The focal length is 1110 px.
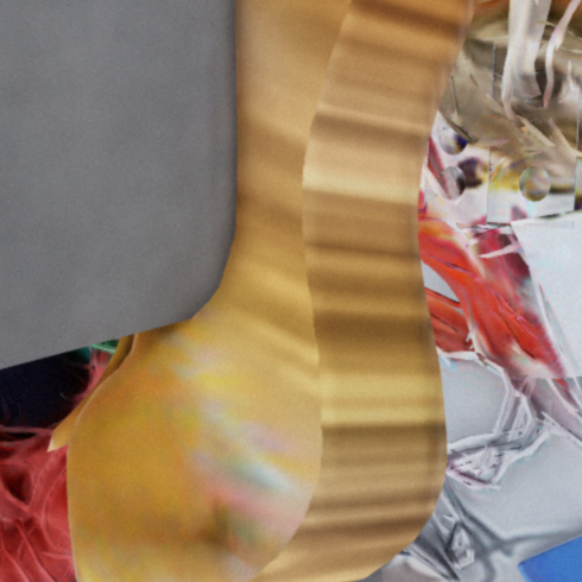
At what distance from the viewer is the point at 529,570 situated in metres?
0.399

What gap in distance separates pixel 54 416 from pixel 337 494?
17.45 inches

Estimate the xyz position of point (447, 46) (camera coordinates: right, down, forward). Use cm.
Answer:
(1.5, -2.4, 10.8)

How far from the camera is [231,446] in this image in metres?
0.096

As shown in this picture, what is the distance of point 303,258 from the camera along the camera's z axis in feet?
0.341

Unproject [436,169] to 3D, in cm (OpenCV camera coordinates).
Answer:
(4.4, -3.7, 33.5)

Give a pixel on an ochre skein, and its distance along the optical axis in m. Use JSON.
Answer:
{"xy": [340, 81], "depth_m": 0.102}

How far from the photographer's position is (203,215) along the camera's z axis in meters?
0.103

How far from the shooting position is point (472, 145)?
12.80 inches

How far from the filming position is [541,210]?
0.314 metres

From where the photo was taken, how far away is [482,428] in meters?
0.409

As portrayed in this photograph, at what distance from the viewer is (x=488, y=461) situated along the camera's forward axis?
0.403m
